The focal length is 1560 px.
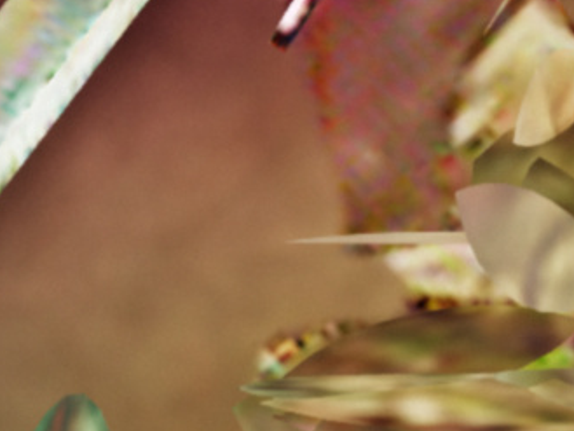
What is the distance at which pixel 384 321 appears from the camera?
324 millimetres

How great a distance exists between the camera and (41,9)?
32.2 centimetres

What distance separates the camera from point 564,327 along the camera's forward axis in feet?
1.071

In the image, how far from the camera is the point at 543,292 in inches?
11.32

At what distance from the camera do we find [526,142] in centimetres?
30.8

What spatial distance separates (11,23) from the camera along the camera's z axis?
321 mm

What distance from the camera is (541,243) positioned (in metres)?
0.291
